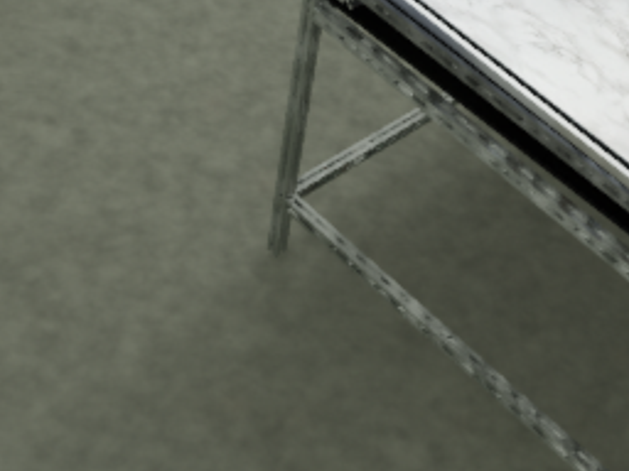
### How far is the spot at (293, 155) away from the spot at (617, 182)? In m, please.
0.80

### The spot at (463, 77) or the spot at (293, 155), farther from camera?
spot at (293, 155)

### how far apart the spot at (485, 82) and the spot at (622, 136)
In m, please.
0.24

### Give the depth of the spot at (558, 8) relative to the camera. In m, please.
2.45

### How far does the camera sit from the spot at (485, 82)? In m, please.
2.33

### The spot at (617, 182) is how far from the camera? In m, please.
2.21

